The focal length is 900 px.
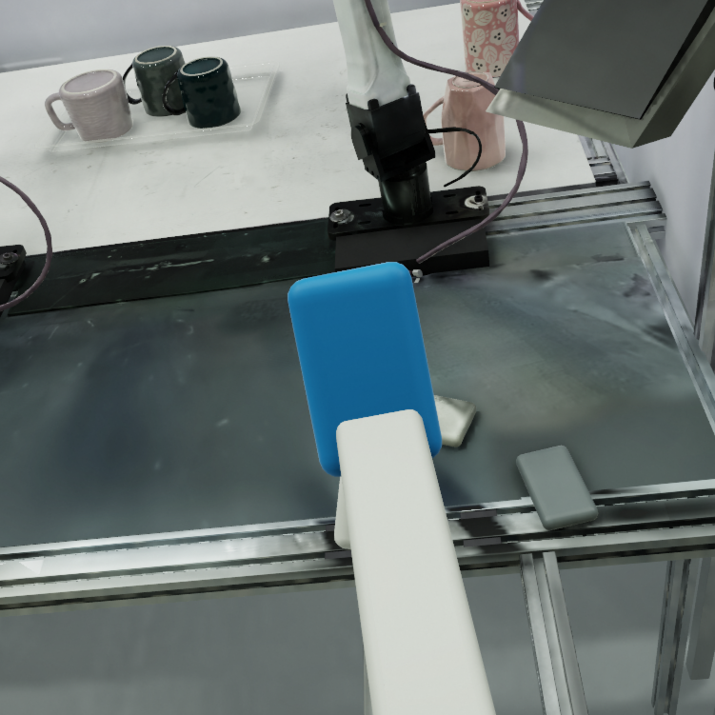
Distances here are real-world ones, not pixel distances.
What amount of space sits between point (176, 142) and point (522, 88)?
898 mm

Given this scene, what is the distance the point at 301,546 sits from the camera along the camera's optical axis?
79.1 centimetres

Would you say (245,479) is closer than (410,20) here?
Yes

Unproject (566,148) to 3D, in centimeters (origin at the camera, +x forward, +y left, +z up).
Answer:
(124.2, -28.7, 28.7)

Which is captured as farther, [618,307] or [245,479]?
[618,307]

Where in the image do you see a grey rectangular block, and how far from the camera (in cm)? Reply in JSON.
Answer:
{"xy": [552, 495], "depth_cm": 77.5}

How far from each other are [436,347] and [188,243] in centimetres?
41.5

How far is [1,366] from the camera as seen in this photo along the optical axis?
1.058 meters

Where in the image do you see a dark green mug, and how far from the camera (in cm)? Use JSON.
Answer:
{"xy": [198, 82], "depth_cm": 140.7}

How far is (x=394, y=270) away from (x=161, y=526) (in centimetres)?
56.5

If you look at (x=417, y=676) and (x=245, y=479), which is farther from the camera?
(x=245, y=479)

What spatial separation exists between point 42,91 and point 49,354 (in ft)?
2.747

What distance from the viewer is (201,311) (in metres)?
1.080

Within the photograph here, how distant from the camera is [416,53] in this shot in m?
1.562

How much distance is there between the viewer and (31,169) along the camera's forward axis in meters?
1.447

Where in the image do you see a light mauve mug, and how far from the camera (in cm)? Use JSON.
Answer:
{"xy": [94, 89], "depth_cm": 142.2}

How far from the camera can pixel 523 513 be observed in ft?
2.566

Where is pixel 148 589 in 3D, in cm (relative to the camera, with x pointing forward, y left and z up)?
(78.9, 18.3, -20.4)

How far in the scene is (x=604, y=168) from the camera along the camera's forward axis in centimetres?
121.6

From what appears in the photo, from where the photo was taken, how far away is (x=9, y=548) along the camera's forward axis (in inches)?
33.08
